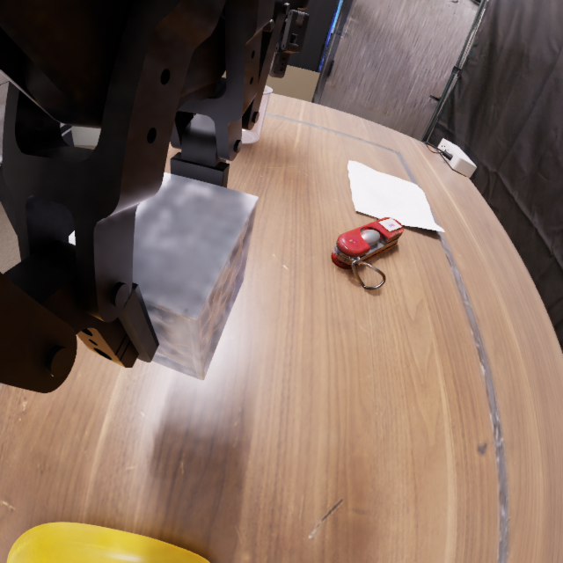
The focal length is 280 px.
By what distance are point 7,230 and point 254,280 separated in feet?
6.54

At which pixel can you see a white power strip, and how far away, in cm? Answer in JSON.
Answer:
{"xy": [457, 156], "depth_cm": 61.5}

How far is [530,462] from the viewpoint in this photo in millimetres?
183

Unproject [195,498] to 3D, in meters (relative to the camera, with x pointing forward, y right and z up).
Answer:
(0.140, -0.056, -0.142)

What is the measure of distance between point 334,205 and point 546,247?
460mm

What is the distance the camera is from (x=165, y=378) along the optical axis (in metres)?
0.19

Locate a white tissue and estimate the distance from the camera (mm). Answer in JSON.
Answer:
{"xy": [368, 189], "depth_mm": 419}

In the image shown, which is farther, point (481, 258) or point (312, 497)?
point (481, 258)

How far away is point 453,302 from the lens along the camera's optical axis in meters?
0.31

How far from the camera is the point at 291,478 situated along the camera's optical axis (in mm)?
162

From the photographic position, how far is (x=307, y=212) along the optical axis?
344 millimetres

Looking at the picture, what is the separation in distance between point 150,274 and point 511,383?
1.263 feet

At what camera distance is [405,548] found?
131mm

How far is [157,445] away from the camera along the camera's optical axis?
0.16m

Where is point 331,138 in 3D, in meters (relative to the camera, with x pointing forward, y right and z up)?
(0.530, 0.104, 0.300)

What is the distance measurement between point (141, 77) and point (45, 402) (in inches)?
9.19

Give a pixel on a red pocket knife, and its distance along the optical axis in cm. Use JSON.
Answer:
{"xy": [376, 244], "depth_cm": 31.0}

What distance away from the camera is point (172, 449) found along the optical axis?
0.516ft

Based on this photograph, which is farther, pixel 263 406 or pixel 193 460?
pixel 263 406

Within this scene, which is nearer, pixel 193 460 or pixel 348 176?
pixel 193 460
